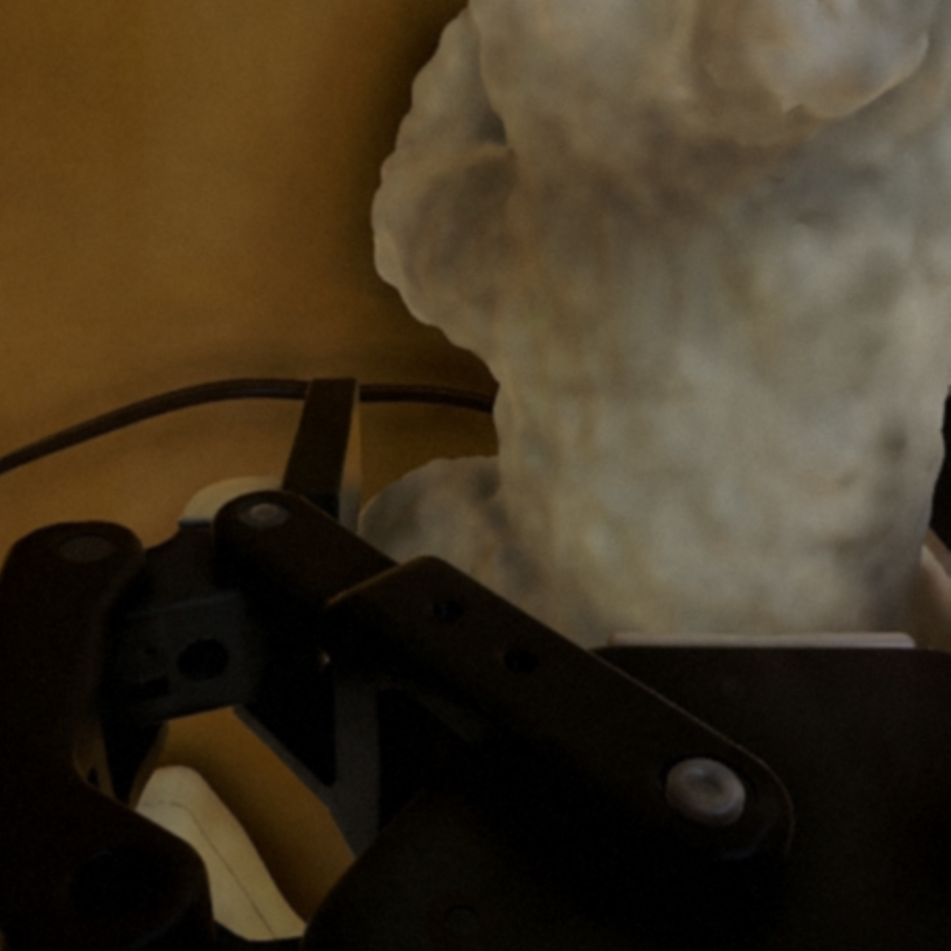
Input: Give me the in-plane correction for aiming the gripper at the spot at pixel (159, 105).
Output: left: 80 mm, up: 42 mm
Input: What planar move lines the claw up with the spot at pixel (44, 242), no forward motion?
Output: left: 105 mm, up: 16 mm
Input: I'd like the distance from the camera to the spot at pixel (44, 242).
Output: 195 mm
